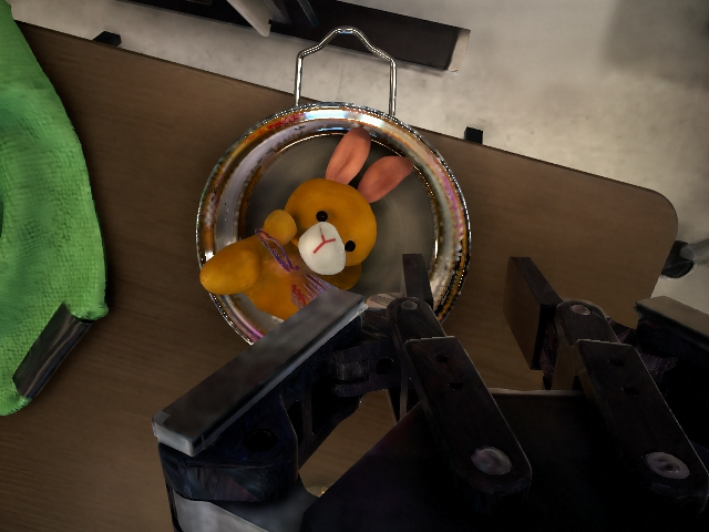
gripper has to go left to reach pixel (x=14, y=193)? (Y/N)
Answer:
Y.
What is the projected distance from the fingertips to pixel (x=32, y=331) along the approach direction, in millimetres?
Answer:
28 millimetres from the fingertips.
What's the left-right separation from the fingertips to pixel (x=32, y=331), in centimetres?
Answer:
It's 19 centimetres to the left.
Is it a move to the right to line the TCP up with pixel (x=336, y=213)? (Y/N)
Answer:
N.
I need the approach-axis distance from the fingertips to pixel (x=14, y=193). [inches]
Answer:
Looks like 1 inch.
